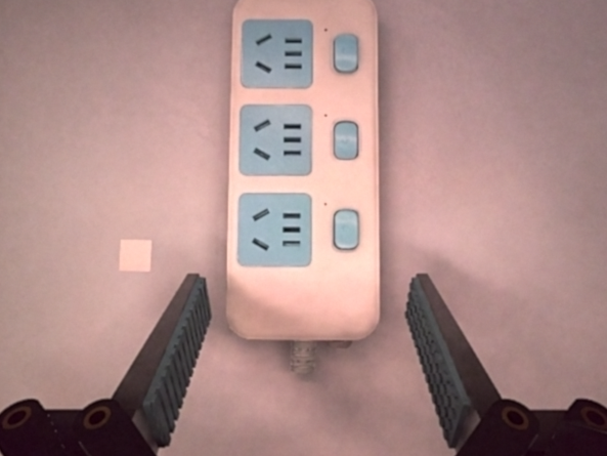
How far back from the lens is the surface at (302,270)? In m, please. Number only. 0.168
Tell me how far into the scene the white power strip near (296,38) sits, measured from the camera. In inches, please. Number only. 6.9
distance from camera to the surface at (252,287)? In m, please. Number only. 0.168
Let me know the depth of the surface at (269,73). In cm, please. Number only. 17.5
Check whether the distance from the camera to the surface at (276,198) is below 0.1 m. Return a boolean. false
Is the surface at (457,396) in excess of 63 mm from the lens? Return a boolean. true
